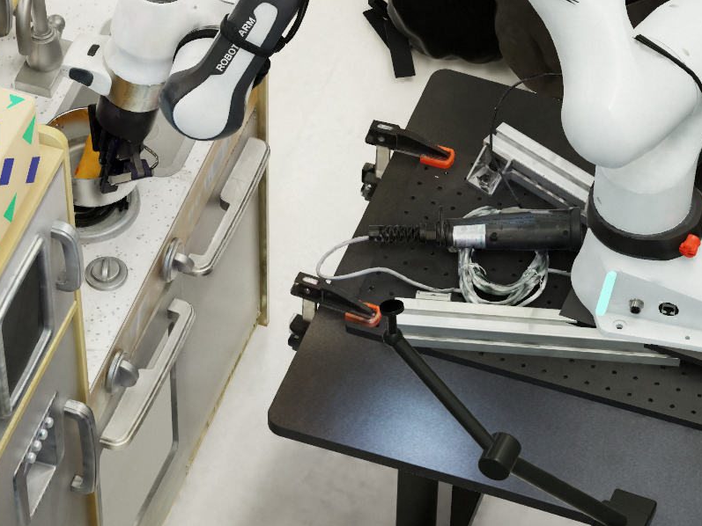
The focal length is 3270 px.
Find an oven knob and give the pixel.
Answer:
[122, 370]

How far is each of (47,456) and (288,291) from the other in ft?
3.136

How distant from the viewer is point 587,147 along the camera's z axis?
3.457 metres

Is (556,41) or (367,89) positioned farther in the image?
(367,89)

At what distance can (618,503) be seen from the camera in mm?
3605

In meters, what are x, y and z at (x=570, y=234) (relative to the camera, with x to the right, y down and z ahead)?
(0.255, -0.033, 3.806)

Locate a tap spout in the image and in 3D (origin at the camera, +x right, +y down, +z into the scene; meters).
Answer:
[36, 3], at (-0.399, -0.329, 4.141)

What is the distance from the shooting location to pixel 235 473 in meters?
4.532

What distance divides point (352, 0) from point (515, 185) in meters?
1.274

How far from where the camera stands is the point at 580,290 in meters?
3.747

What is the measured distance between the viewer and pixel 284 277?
4765 mm

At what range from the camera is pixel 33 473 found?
12.632ft

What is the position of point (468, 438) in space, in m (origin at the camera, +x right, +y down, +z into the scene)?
(0.132, 0.198, 3.687)

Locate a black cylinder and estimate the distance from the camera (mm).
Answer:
(549, 223), 3811 mm

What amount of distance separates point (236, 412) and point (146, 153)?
0.515m

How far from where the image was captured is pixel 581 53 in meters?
3.462

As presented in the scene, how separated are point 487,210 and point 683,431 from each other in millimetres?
381

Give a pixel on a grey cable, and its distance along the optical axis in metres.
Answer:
[472,274], 3.795 metres

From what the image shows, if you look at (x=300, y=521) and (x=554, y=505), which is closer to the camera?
(x=554, y=505)

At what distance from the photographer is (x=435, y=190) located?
12.847ft

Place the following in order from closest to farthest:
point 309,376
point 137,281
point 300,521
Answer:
point 309,376, point 137,281, point 300,521
